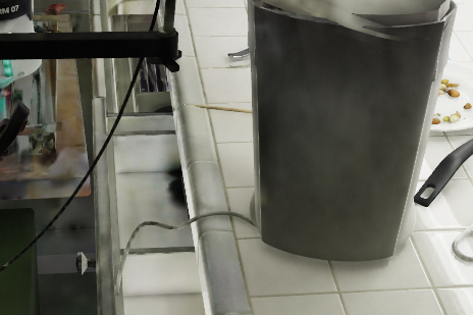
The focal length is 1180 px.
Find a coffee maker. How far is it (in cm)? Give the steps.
Position in the image: (368, 3)
Opposite edges: (252, 89), (439, 89)
Size in pixels = 439 - 252 = 187 px
Physical size ≈ 20.7 cm
Distance = focal length · physical size / size in pixels = 1180 · 20.7 / 187 = 130.6 cm
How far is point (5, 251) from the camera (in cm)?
222.9
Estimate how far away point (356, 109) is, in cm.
127.6
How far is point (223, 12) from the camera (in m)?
2.004
